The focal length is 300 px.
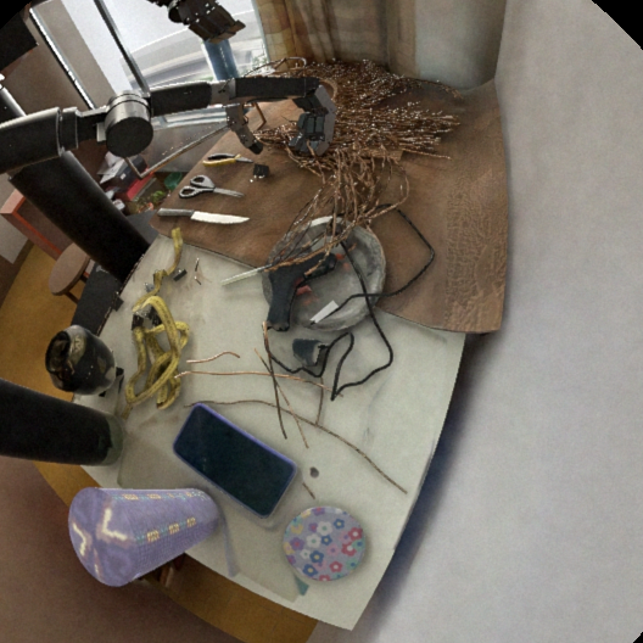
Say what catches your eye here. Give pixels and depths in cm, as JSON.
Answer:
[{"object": "knife", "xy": [171, 212], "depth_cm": 52.3}, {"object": "black flask", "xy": [20, 432], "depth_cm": 19.0}, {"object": "purple patterned cylinder", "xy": [129, 529], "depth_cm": 15.7}, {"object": "black cable", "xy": [309, 346], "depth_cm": 36.6}, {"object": "phone", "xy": [255, 488], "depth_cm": 31.1}, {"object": "colourful round case", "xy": [325, 537], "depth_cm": 27.3}]

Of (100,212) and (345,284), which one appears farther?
(100,212)

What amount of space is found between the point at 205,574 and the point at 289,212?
47.74 inches

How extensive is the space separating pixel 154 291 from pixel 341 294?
30.3 centimetres

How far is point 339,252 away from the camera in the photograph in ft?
1.40

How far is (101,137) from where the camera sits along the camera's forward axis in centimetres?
26.3

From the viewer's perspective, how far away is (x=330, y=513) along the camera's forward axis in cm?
28.5

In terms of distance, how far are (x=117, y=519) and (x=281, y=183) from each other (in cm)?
55.2

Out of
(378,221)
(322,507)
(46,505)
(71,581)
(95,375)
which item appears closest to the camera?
(322,507)

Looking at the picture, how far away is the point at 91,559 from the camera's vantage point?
0.467ft

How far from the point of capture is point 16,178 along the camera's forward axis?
364mm

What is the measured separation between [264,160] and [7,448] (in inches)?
25.34

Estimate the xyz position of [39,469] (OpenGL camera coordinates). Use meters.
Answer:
(-1.557, -0.787, -1.007)

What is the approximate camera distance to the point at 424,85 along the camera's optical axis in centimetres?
67.5

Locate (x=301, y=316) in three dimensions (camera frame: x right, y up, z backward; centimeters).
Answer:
(-2.7, 0.7, -40.3)

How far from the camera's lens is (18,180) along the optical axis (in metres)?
0.37

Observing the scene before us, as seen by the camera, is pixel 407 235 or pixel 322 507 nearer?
pixel 322 507

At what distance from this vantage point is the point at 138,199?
1.41m
